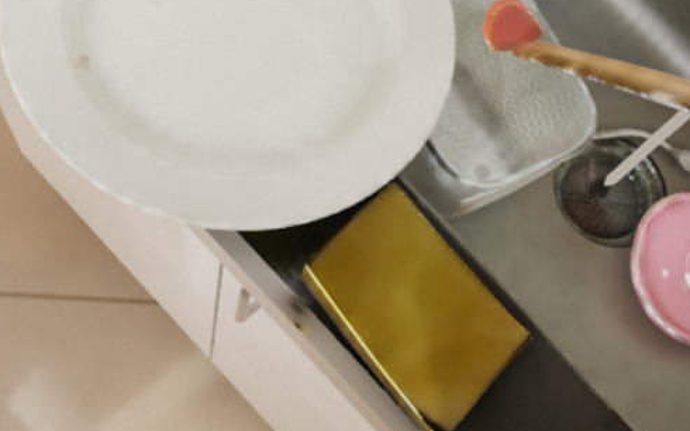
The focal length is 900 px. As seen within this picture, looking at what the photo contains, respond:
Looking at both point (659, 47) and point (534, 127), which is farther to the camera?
point (659, 47)

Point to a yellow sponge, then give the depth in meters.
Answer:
(409,342), 0.480 meters

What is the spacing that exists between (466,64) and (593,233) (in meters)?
0.161

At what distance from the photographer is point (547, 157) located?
0.619m

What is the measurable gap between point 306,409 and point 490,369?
42.7 centimetres

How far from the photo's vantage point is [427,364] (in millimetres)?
478

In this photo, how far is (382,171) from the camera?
1.612 feet

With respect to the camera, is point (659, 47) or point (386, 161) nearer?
point (386, 161)

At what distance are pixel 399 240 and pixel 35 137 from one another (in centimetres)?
68.0

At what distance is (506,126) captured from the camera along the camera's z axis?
0.659 m

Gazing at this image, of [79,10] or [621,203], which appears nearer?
[79,10]

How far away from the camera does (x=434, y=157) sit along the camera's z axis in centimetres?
54.2

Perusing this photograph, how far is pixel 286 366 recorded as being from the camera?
0.811 metres

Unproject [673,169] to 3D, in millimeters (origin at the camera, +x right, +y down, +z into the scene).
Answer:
(252, -35, 689)

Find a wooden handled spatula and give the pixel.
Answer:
(513, 16)

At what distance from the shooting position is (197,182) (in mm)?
474

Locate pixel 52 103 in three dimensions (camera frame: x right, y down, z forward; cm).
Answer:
(-15.2, -5.8, 47.0)

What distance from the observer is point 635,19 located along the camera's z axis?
28.22 inches

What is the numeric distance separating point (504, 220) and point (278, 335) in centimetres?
21.9
